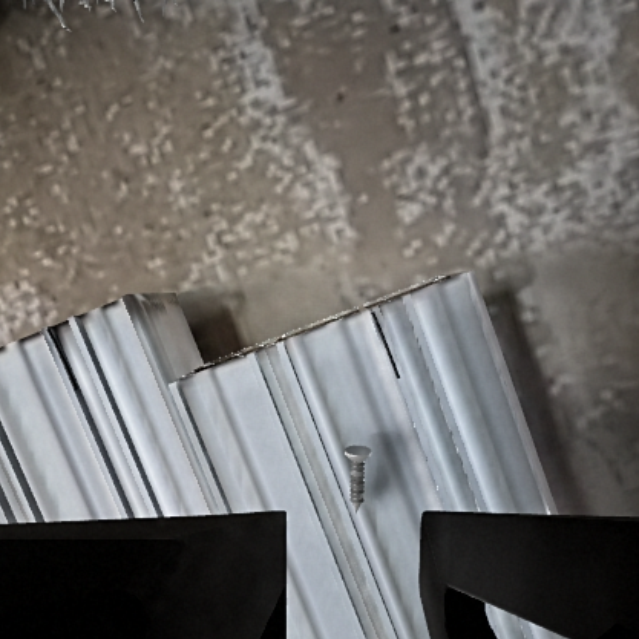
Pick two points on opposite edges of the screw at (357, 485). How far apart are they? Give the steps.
Actual span ≈ 1.9 cm
Edge pixels: (357, 446), (357, 510)
Span in the image = 510 - 446 = 64 px
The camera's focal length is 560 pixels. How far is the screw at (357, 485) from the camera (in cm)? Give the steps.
Distance from the camera = focal length × actual span / span in the image = 560 × 1.9 / 64 = 16.6 cm
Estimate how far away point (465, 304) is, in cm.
15.3
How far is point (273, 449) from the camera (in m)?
0.165
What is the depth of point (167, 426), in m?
0.167
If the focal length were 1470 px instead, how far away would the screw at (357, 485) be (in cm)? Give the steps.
Distance from the camera = focal length × actual span / span in the image = 1470 × 1.9 / 64 = 43.6 cm
